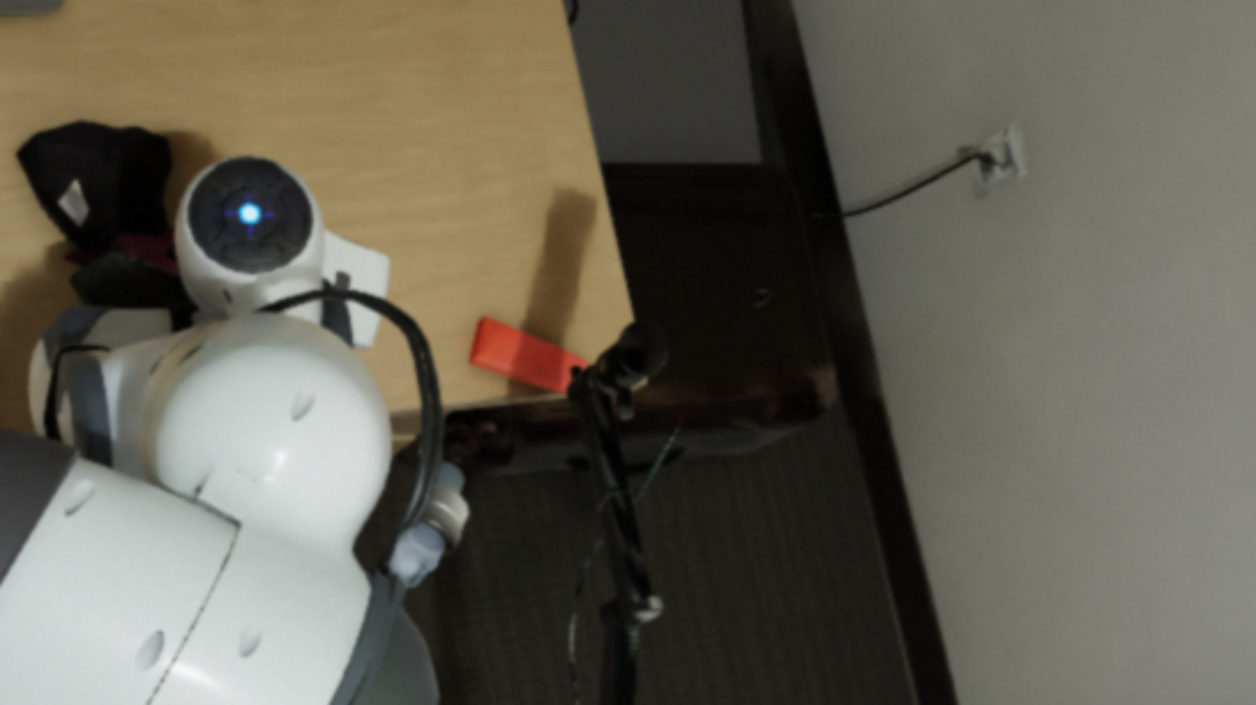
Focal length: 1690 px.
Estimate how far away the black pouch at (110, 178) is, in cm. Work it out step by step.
True size ≈ 10.9 cm
Opposite edges: (37, 198), (172, 163)
Apparent size = √((172 - 37)² + (198 - 163)²) = 139 px
Depth = focal length × true size / apparent size = 1690 × 10.9 / 139 = 132.5 cm
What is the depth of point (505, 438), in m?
2.103
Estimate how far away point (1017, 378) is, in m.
2.241
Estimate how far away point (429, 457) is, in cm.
71.3
